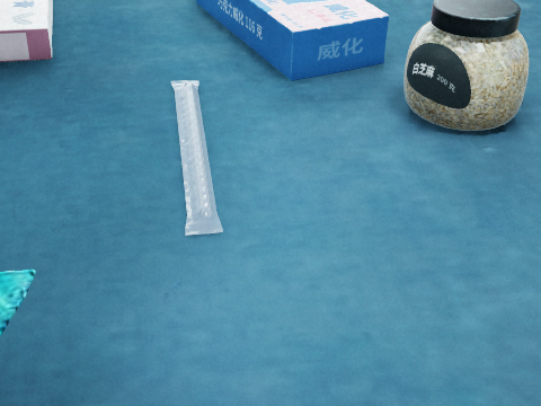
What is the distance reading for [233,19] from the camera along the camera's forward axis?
2.716 feet

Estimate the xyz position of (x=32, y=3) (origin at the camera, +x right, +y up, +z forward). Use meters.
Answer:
(-0.221, 0.185, 0.808)

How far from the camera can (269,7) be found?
0.771 metres

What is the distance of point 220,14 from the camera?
0.854 m

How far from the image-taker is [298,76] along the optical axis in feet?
2.451

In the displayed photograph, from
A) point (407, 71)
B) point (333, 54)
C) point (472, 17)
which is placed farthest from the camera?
point (333, 54)

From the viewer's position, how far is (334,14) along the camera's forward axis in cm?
76.1

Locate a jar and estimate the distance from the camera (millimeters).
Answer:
[433,79], 655 millimeters

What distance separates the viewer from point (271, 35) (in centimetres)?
76.3

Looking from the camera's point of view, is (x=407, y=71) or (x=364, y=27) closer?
(x=407, y=71)

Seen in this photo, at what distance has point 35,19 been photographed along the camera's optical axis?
774 millimetres

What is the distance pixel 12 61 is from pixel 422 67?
35.9 cm

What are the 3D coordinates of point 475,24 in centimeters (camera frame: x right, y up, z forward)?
(15.0, 13.1, 63.4)

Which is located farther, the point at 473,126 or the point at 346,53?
the point at 346,53

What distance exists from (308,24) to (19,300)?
47.1cm

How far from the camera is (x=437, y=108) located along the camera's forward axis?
0.665 m

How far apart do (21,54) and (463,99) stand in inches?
15.15

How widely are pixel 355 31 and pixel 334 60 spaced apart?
3.1cm
